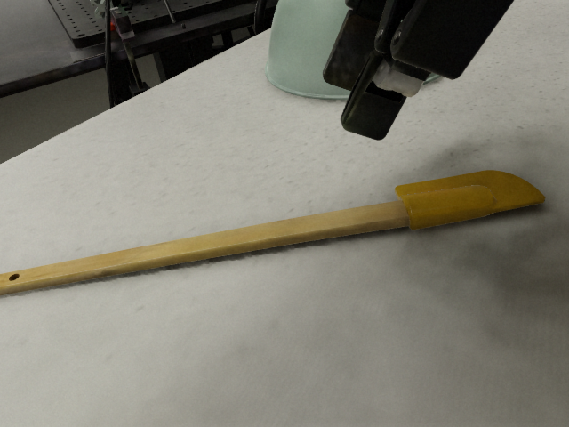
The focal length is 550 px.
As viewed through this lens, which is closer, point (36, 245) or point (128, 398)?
point (128, 398)

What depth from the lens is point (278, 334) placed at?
9.29 inches

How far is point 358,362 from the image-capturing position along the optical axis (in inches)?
8.59

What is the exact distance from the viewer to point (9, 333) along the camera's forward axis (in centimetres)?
26.2

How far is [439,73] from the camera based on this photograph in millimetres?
201

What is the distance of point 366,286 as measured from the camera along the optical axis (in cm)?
25.2

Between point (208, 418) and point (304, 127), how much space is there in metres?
0.230

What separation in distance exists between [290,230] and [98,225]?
0.121 metres

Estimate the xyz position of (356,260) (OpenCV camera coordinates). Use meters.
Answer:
(0.035, 0.023, 0.267)

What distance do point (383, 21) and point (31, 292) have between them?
21.6 centimetres

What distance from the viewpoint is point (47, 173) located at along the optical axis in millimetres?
388

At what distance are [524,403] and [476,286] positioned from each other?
0.194 feet

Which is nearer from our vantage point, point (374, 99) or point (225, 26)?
point (374, 99)

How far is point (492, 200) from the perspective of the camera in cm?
27.7

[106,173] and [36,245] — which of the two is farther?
[106,173]

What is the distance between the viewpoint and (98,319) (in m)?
0.260

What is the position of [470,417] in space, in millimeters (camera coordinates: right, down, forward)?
(65, 72, 192)
